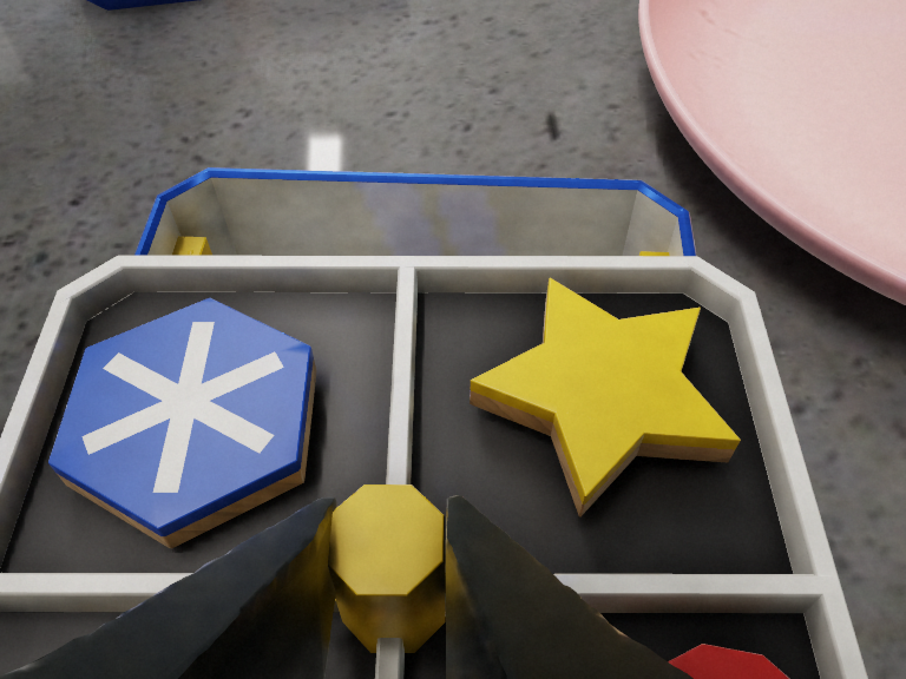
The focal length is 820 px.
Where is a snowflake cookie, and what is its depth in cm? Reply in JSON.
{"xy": [151, 459], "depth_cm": 10.8}
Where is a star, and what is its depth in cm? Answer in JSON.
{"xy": [597, 375], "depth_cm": 11.6}
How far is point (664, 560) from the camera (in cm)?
10.8
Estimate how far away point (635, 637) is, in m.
0.102
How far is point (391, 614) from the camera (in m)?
0.090
